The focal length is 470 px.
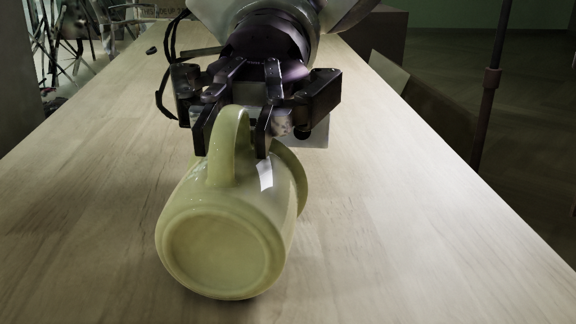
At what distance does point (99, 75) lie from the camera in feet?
2.74

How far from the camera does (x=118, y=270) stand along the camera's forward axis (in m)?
0.34

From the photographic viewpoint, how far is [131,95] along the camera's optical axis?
730mm

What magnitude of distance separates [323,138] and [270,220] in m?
0.20

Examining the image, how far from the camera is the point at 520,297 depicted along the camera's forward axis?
0.33 m

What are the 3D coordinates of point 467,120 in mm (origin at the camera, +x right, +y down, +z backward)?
(736, -169, -1931)

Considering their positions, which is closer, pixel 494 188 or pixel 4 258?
pixel 4 258

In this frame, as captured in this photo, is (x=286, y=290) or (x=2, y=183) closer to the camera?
(x=286, y=290)

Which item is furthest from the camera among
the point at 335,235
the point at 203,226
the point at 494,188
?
the point at 494,188

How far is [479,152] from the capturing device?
1.04m

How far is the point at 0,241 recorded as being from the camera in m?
0.37

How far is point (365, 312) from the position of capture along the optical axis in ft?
1.02

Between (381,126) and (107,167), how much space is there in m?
0.35

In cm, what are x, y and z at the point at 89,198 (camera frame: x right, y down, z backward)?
(-18.5, 3.4, -43.9)

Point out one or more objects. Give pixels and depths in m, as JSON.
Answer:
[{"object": "grey chair", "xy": [111, 27], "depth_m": 2.051}, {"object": "tripod stand", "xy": [492, 82], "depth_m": 0.969}]

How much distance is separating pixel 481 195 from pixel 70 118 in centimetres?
51.9

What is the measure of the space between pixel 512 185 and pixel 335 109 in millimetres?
1607

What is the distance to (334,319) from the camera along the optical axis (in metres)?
0.30
